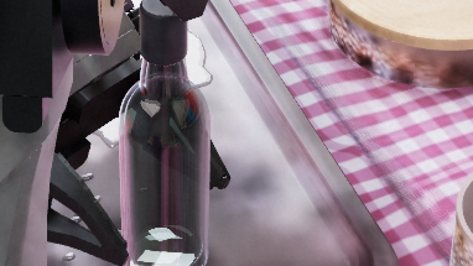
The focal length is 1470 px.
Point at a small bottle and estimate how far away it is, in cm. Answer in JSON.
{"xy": [175, 207], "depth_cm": 78.7}
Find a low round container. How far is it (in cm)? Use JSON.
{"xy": [455, 64], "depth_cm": 98.7}
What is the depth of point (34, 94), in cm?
39.2
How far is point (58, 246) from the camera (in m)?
0.849
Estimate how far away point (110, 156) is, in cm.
91.6
